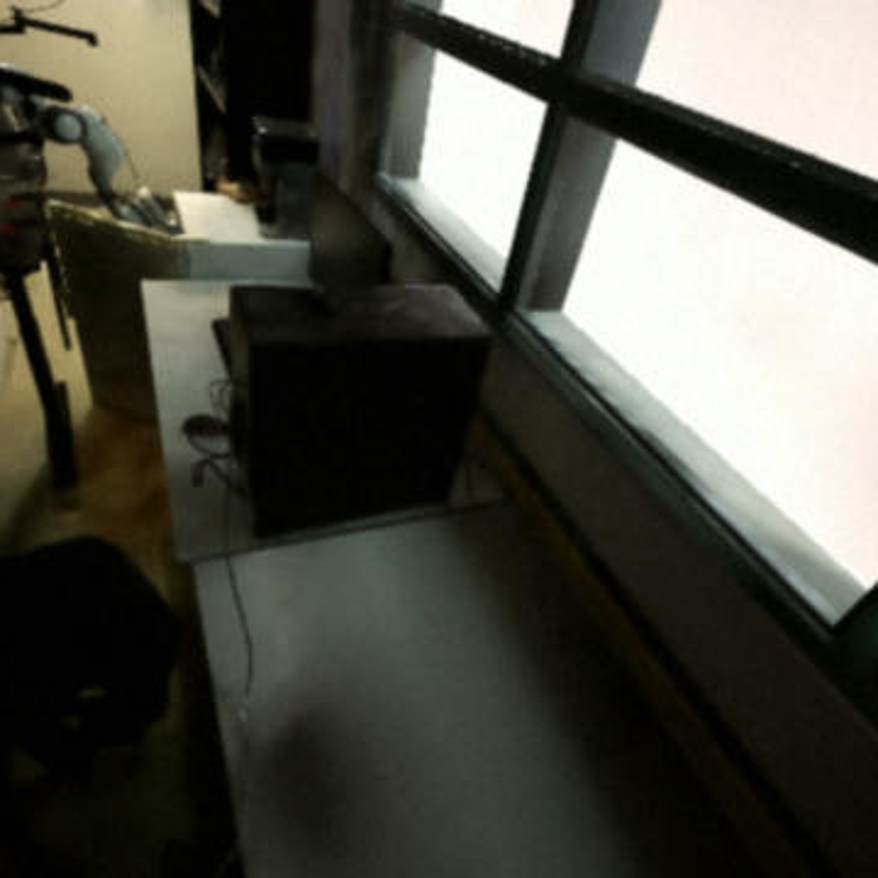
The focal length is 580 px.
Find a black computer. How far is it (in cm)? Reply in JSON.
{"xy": [347, 432], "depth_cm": 117.0}
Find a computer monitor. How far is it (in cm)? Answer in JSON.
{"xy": [345, 252], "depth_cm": 157.1}
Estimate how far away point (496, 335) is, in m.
1.529
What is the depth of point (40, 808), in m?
1.375
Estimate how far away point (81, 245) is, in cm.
202.9
